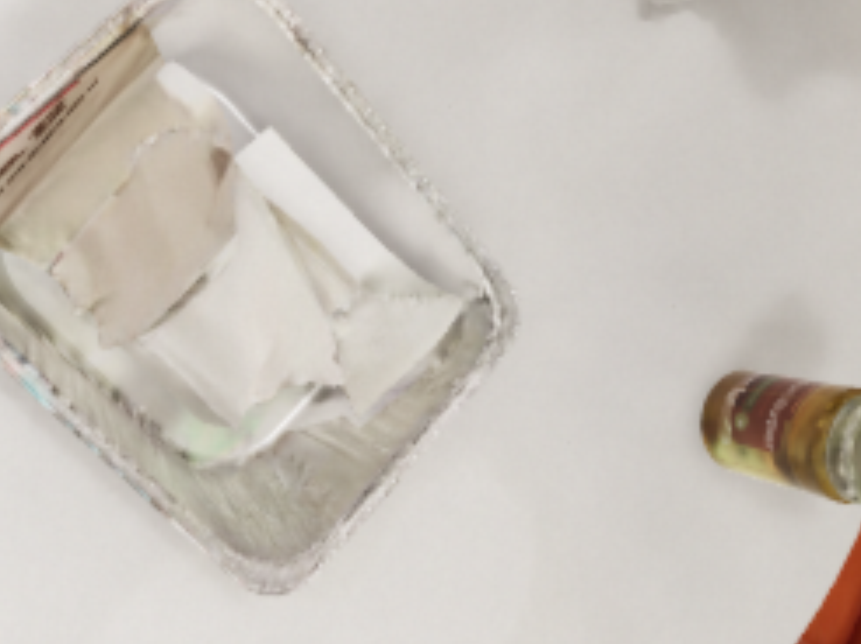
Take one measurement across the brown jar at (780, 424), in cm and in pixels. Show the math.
Real size ≈ 8.6 cm
Edge pixels: (770, 482), (790, 374)
Size in the image = √((790 − 770)² + (482 − 374)²) = 110 px
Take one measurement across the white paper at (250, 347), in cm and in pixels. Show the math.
Real size ≈ 16.6 cm
Edge pixels: (192, 415), (360, 223)
Size in the image = √((360 − 192)² + (415 − 223)²) = 255 px
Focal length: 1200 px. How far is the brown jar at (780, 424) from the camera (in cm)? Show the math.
Depth = focal length × real size / size in the image = 1200 × 8.6 / 110 = 93.8 cm
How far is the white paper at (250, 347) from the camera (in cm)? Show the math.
Depth = focal length × real size / size in the image = 1200 × 16.6 / 255 = 78.1 cm
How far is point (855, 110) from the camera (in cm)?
108.1
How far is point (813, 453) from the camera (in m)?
0.891
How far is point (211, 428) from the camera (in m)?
0.799
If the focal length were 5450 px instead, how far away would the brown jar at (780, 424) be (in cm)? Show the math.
Depth = focal length × real size / size in the image = 5450 × 8.6 / 110 = 426.1 cm
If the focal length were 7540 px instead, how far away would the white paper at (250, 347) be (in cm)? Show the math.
Depth = focal length × real size / size in the image = 7540 × 16.6 / 255 = 490.8 cm
